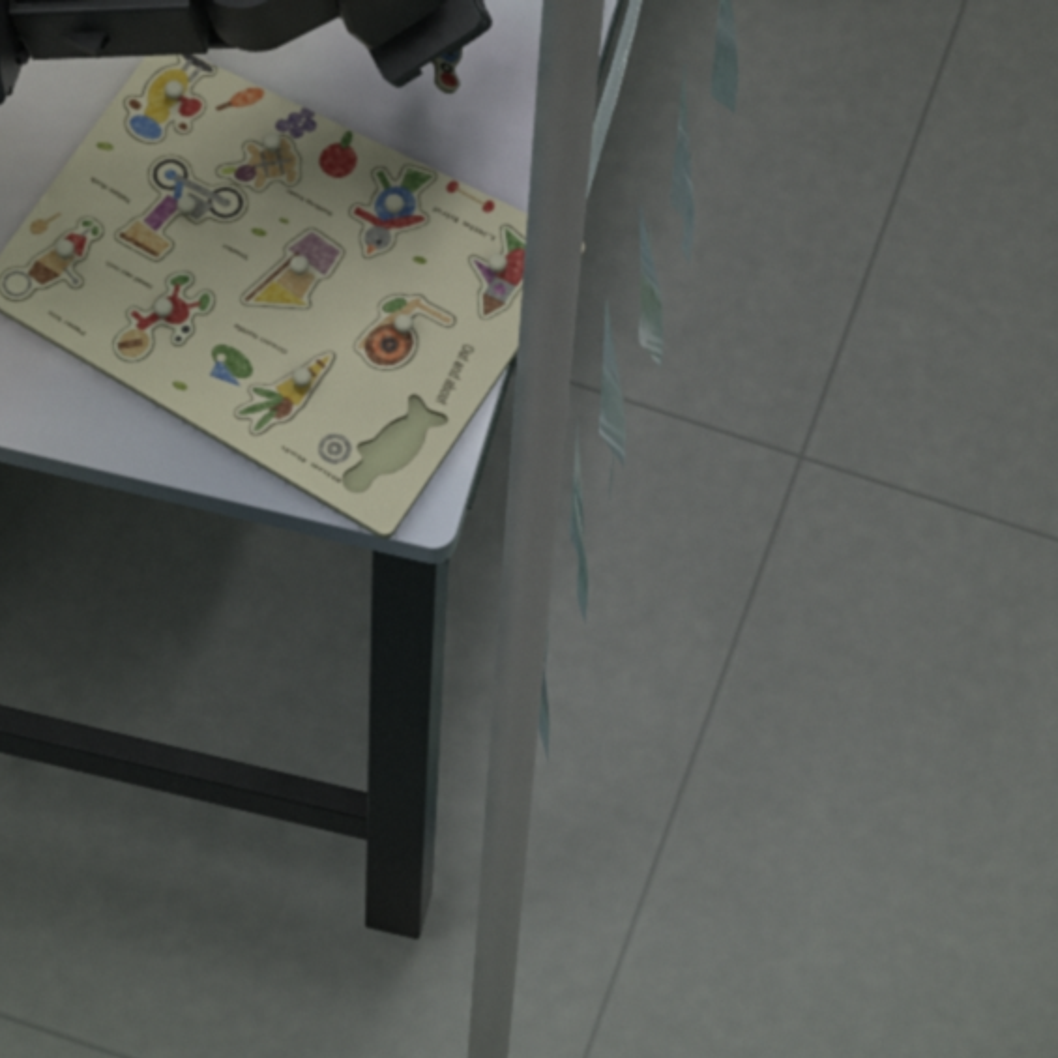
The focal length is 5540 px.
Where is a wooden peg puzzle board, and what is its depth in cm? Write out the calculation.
Position in the image: (379, 470)
Edge pixels: (74, 152), (486, 395)
Apparent span = √((486 - 74)² + (395 - 152)²) = 478 px
Actual span ≈ 29.0 cm
Depth = focal length × actual span / apparent span = 5540 × 29.0 / 478 = 336.1 cm
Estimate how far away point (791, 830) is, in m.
3.92
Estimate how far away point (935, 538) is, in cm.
402.1
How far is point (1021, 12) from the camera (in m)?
4.21
